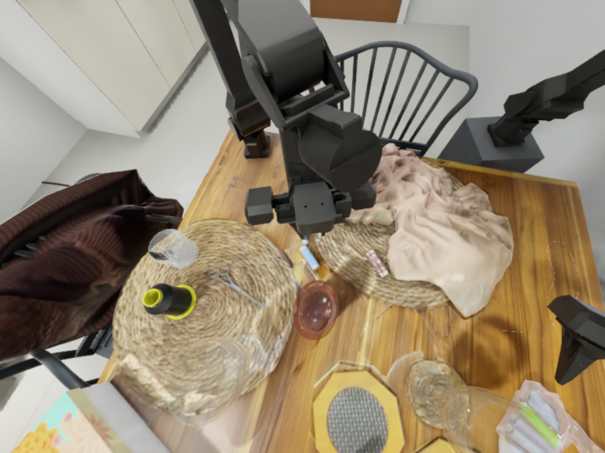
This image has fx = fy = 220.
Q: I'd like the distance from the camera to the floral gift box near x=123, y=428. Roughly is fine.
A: Approx. 0.34m
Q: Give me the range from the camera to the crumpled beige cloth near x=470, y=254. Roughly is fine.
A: Approx. 0.39m
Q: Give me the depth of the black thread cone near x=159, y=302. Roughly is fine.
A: Approx. 0.37m
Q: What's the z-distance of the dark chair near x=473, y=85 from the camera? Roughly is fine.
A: Approx. 0.61m
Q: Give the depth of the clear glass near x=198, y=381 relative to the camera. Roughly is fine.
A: Approx. 0.30m
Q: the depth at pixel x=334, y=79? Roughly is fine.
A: Approx. 0.22m
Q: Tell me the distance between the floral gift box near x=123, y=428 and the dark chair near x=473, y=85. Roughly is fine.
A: Approx. 1.04m
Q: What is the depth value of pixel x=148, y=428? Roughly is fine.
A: Approx. 0.37m
